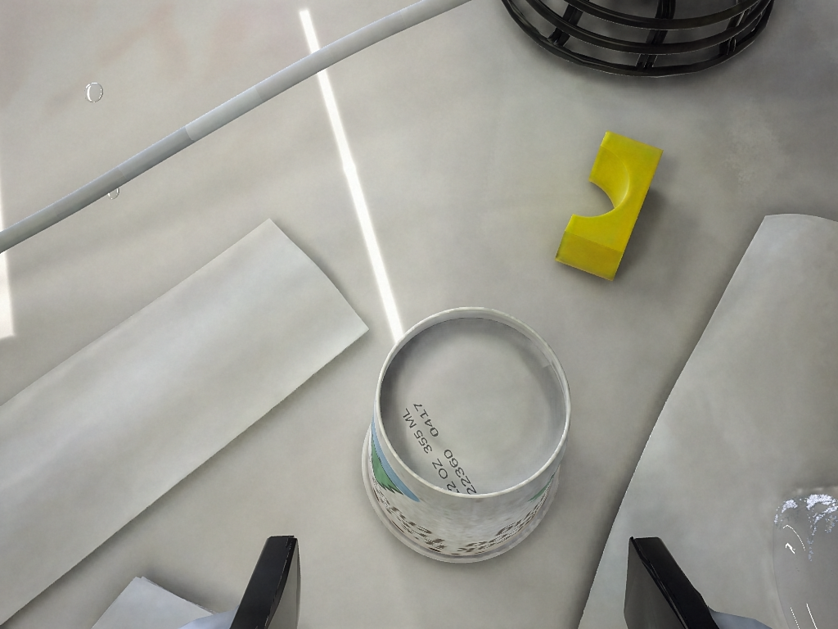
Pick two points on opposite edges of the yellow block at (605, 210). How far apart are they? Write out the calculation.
Actual size ≈ 6.8 cm
Edges: (583, 270), (633, 140)
Size in pixels = √((633 - 583)² + (270 - 140)²) = 139 px
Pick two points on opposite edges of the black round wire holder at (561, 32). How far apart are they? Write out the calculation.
Actual size ≈ 12.6 cm
Edges: (531, 38), (755, 38)
Size in pixels = 755 - 531 = 224 px
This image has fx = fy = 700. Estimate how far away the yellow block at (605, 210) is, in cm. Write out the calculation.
Distance = focal length × actual size / size in pixels = 700 × 6.8 / 139 = 34.2 cm
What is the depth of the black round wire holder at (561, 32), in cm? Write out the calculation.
Distance = focal length × actual size / size in pixels = 700 × 12.6 / 224 = 39.4 cm
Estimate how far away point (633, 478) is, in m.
0.305
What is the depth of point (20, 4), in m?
0.427
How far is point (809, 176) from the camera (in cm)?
37.0
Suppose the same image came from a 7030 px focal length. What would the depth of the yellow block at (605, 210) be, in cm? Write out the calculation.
Distance = focal length × actual size / size in pixels = 7030 × 6.8 / 139 = 343.9 cm
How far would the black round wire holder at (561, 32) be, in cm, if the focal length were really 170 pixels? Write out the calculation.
Distance = focal length × actual size / size in pixels = 170 × 12.6 / 224 = 9.6 cm
